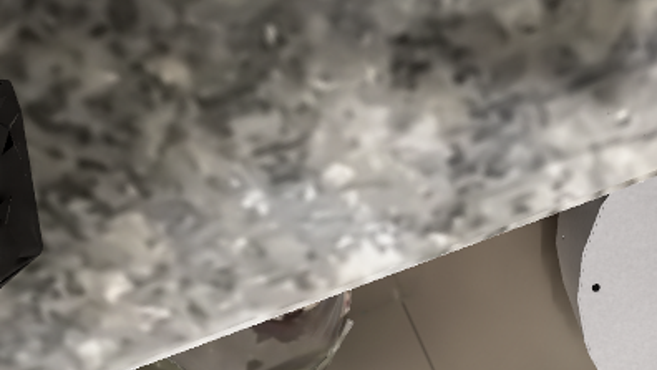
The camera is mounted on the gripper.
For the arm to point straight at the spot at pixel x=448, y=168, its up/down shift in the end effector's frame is 0.018 m down.
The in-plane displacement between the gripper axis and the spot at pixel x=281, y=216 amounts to 0.033 m left and 0.030 m down.
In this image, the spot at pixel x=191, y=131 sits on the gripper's left.
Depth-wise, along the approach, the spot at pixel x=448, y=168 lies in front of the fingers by 0.065 m.
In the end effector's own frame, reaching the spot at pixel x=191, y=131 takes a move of 0.051 m left, 0.011 m down and 0.066 m forward.
